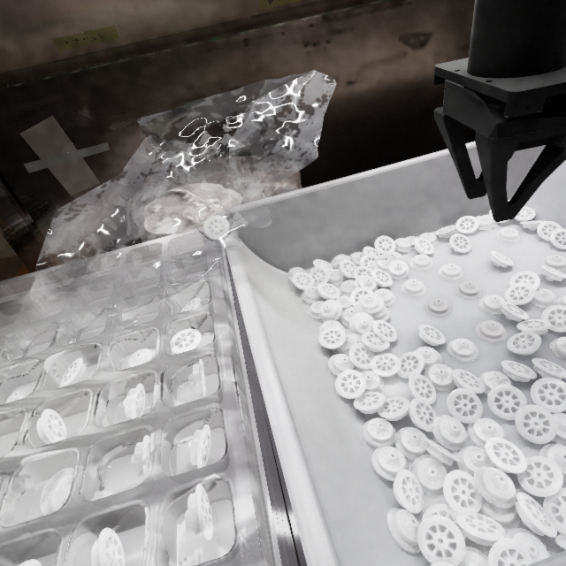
Question: how far away is the single heaped wheel seen at 416,366 from the white plastic wheel seen at 432,309
Answer: 8.4 cm

Question: camera to the single heaped wheel seen at 416,366 distance pls
Answer: 35.0 cm

Question: Does the white plastic wheel seen at 432,309 fall at a range of less than 20 cm from the camera? True or false?
Answer: false

Question: I need to know: is the clear plastic bag seen at 201,222 nearer the camera than the spot at 534,43 is? True or false?
Answer: false

Question: What is the depth value of the spot at 265,390?
Answer: 26.8 cm

